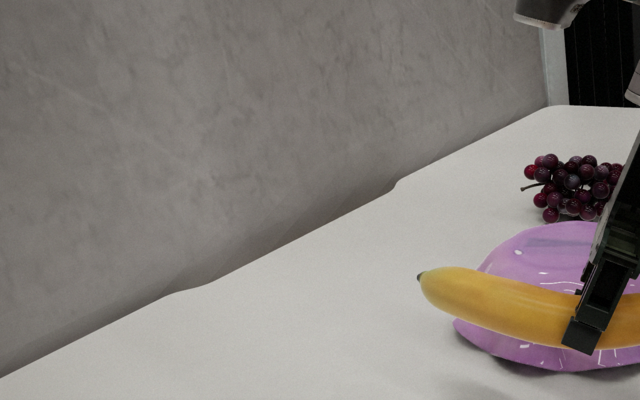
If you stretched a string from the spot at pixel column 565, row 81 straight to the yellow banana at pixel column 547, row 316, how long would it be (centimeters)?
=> ~97 cm
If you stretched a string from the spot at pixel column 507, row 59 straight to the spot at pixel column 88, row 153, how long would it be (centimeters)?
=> ~74 cm
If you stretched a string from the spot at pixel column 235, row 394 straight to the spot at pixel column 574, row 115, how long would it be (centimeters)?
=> ~83 cm
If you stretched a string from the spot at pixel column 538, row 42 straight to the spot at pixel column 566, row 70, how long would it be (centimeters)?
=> ~9 cm
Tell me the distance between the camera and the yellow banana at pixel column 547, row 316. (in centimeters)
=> ~45 cm
